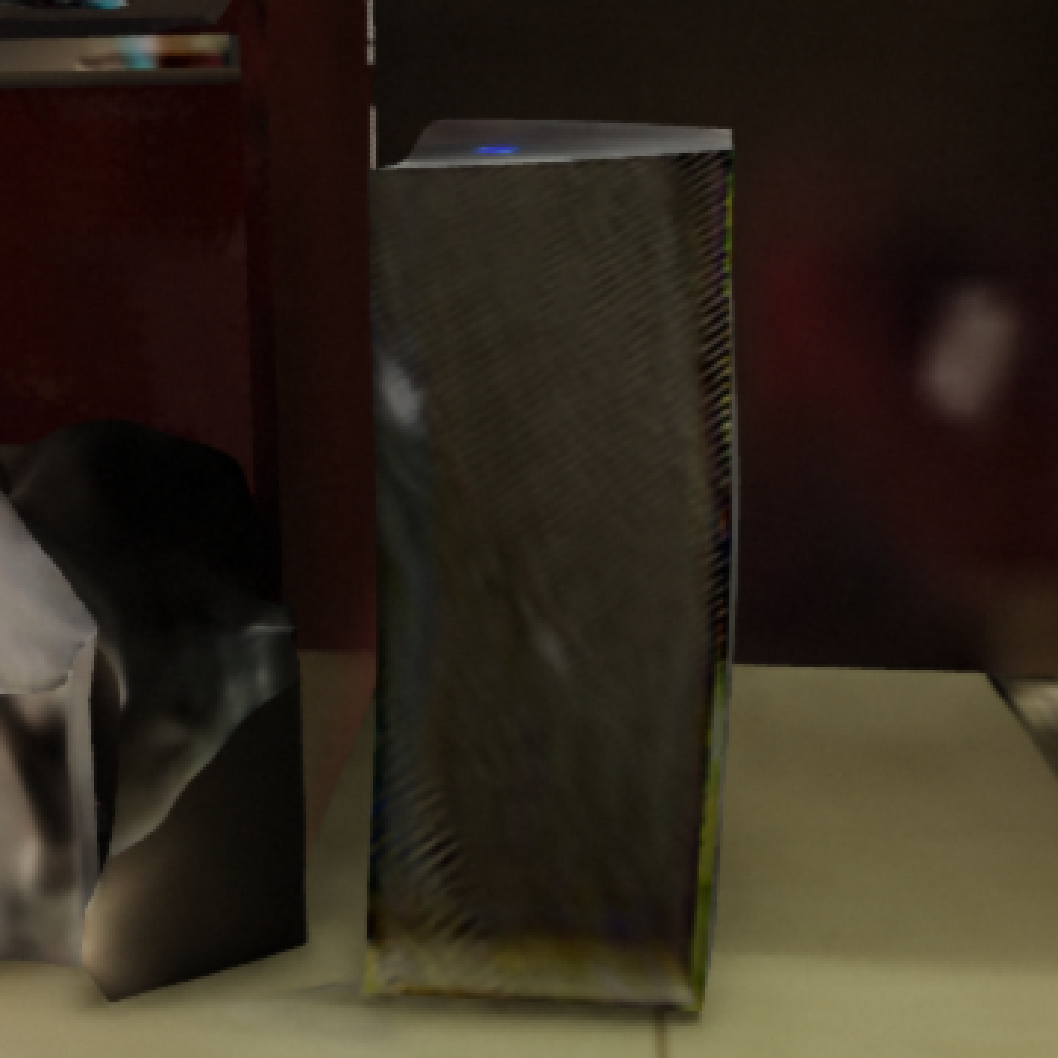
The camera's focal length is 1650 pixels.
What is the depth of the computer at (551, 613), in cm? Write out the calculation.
Real size ≈ 46.0 cm
Endpoints: (550, 1001), (553, 120)
Size in pixels = √((553 - 550)² + (1001 - 120)²) = 881 px
Distance = focal length · real size / size in pixels = 1650 · 46.0 / 881 = 86.2 cm
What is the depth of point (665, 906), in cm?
83.5
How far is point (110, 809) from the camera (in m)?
0.96
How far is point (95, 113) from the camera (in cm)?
138.1
